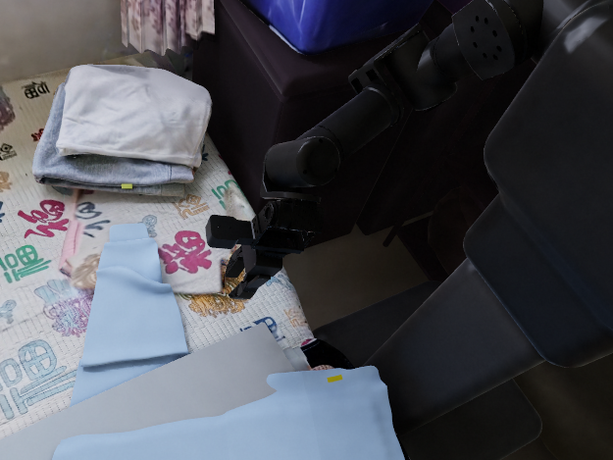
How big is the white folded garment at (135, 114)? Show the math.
Real span: about 35.2 cm
Endpoints: (58, 106), (208, 122)
Span in the image = sqrt((208 - 58)^2 + (122 - 106)^2) = 151 px
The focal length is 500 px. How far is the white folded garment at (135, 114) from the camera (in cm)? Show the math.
Distance = focal length * real span / span in the image = 500 * 35.2 / 151 = 116.6 cm
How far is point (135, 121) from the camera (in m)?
1.177
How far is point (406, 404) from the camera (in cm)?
104.8
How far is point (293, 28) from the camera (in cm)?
100.2
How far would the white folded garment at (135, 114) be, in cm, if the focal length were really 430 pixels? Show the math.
Distance = focal length * real span / span in the image = 430 * 35.2 / 151 = 100.2 cm
